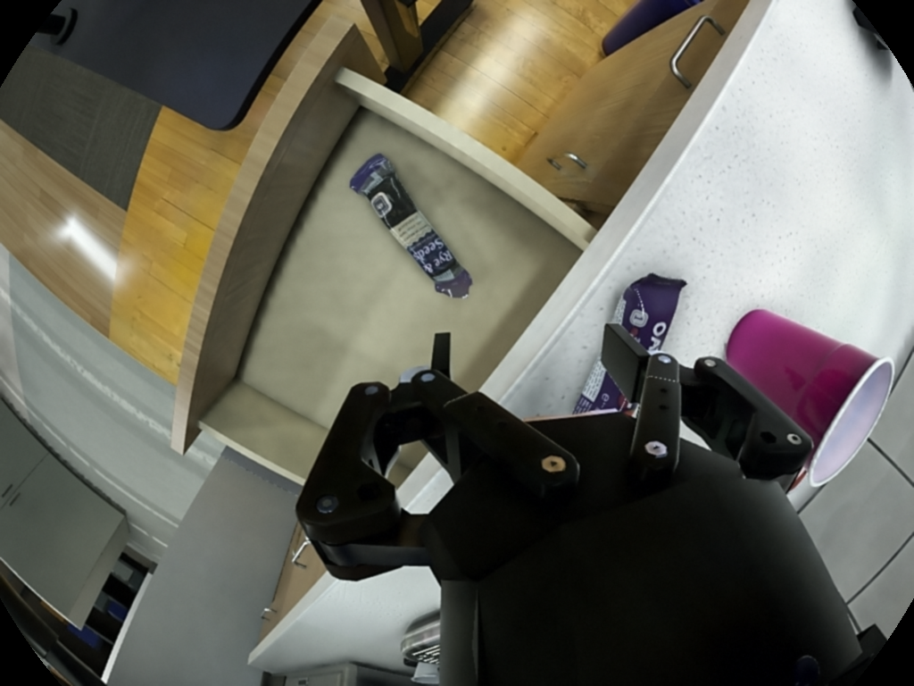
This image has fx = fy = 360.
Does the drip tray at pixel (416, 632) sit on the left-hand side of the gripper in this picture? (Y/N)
Y
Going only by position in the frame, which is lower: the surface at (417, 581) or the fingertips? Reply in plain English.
In the frame, the surface at (417, 581) appears lower than the fingertips.
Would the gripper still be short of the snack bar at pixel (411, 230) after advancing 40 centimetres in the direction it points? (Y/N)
N
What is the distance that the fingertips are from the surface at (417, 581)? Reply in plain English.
From the end effector fingertips to the surface at (417, 581) it is 31.5 centimetres.
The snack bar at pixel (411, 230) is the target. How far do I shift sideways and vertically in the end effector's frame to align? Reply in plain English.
Aligning the claw with the snack bar at pixel (411, 230) in the gripper's frame takes 7.3 centimetres to the left and 3.0 centimetres up.
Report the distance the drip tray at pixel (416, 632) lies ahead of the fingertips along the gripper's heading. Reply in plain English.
The gripper's remaining advance to be level with the drip tray at pixel (416, 632) is 0.7 centimetres.
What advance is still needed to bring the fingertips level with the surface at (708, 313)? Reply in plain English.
In the pointing direction, the distance still to close between the jaws and the surface at (708, 313) is 4.0 centimetres.
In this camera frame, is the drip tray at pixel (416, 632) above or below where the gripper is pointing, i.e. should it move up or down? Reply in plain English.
For the fingers to point right at the drip tray at pixel (416, 632), the wrist-cam view says move down.
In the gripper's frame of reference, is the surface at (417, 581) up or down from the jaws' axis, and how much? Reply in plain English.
For the arm to point straight at the surface at (417, 581), its up/down shift in the end effector's frame is 30.3 centimetres down.
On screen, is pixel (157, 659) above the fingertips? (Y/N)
N.
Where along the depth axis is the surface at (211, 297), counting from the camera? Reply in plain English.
The scene depth at the surface at (211, 297) is 23.3 centimetres.
